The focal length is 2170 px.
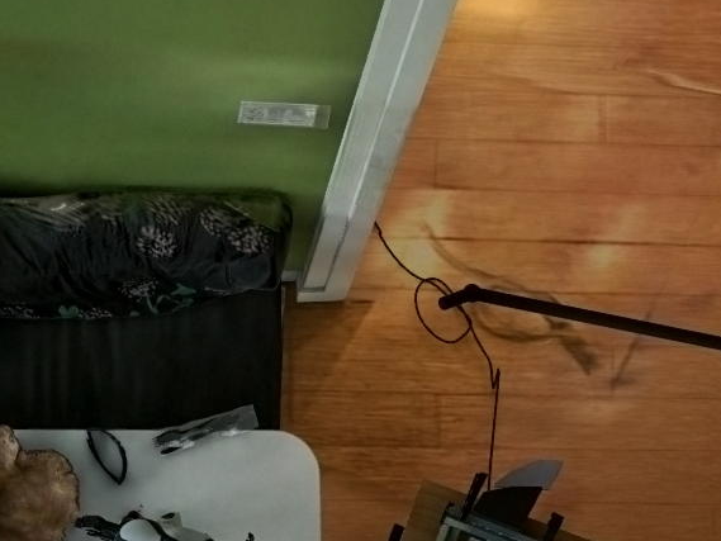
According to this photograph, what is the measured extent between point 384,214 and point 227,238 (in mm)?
877

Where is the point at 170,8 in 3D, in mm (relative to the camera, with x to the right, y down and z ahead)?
(-339, -467, 3868)

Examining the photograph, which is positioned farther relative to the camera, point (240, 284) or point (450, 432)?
point (450, 432)

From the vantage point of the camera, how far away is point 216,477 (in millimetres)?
4586

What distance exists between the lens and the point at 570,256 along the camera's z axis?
556.2cm

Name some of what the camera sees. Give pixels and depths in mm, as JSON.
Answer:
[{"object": "brown wooden bowl", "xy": [39, 501], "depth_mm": 4510}]

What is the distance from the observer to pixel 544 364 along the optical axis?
5.477 meters

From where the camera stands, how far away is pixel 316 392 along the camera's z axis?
5.392m

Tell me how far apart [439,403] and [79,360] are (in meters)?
1.017

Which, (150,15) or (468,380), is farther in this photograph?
(468,380)

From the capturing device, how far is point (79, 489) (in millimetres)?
4545

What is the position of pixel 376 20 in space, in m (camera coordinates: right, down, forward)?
(0.030, -0.449, 3.908)

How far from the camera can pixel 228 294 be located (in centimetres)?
489.0

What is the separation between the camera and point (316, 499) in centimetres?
459.7

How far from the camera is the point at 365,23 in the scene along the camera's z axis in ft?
12.860

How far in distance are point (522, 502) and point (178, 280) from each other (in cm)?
93.3

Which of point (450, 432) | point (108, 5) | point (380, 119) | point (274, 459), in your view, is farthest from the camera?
point (450, 432)

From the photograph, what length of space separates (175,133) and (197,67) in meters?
0.364
